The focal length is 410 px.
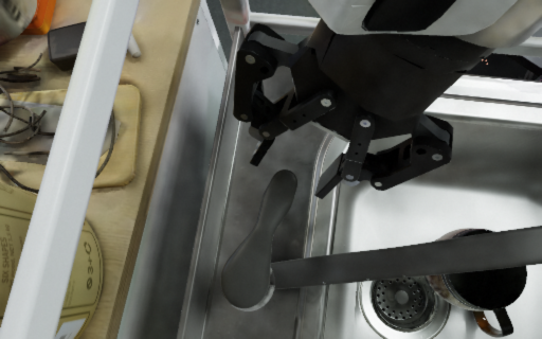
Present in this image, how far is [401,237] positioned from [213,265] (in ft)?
0.914

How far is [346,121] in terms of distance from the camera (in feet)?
0.810

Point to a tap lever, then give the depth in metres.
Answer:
[248, 280], 0.323 metres

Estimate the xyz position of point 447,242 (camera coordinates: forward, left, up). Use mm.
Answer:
(314, -134, -55)

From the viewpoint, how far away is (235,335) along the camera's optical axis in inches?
16.41

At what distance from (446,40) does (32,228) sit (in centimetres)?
17.1

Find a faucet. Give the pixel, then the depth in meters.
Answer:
(437, 257), 0.315 meters

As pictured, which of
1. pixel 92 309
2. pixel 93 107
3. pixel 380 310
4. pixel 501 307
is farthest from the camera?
pixel 380 310

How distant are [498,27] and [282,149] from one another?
0.320m

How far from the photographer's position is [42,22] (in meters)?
0.490

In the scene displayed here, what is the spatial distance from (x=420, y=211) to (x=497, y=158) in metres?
0.119

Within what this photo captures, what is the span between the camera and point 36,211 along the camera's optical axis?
0.151 metres

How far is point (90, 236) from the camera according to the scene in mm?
428

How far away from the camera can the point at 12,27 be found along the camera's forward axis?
1.502 ft

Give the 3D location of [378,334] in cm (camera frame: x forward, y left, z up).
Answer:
(54.7, -14.2, -21.8)

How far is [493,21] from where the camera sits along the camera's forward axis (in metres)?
0.142

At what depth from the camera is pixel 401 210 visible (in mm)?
579

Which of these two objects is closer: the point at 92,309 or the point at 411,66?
the point at 411,66

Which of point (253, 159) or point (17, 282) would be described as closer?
point (17, 282)
